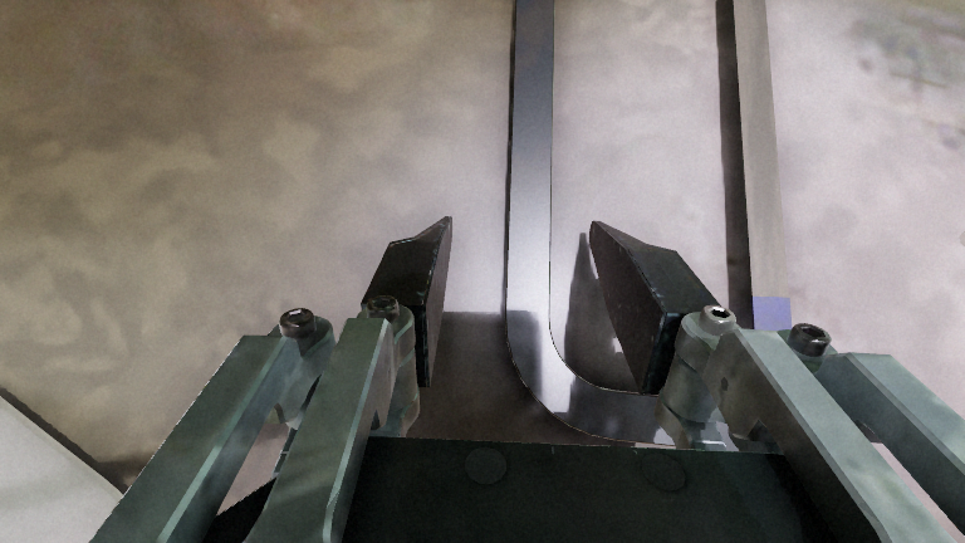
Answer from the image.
From the current fingertip position, the spot at (767, 86) is reached by moving 3 in right, 1 in up and 1 in forward.
Along its own axes, the gripper should go toward the spot at (772, 115) by 3 in right and 1 in up.
To line up on the spot at (542, 155), the camera view shows the gripper should go up.
